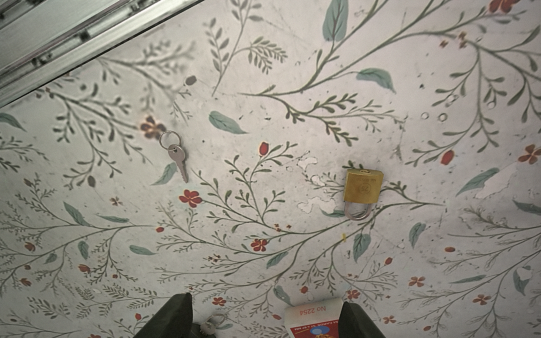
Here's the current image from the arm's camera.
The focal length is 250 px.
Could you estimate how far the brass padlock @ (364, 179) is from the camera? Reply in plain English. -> The brass padlock @ (364, 179) sits 175 mm from the camera.
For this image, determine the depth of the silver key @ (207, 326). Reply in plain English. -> From the viewpoint of this photo, the silver key @ (207, 326) is 261 mm away.
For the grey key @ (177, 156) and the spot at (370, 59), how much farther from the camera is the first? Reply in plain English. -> The difference in camera distance, the grey key @ (177, 156) minus the spot at (370, 59), is 33 mm.
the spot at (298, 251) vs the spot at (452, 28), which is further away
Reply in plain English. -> Of the two, the spot at (298, 251) and the spot at (452, 28), the farther is the spot at (298, 251).
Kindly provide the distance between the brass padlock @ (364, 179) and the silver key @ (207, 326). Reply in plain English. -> The estimated distance from the silver key @ (207, 326) to the brass padlock @ (364, 179) is 226 mm.
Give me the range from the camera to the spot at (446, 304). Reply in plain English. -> Looking through the camera, the spot at (446, 304) is about 230 mm away.
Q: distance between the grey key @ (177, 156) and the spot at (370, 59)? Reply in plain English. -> The distance from the grey key @ (177, 156) to the spot at (370, 59) is 152 mm.
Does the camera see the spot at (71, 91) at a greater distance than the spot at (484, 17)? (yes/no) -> Yes
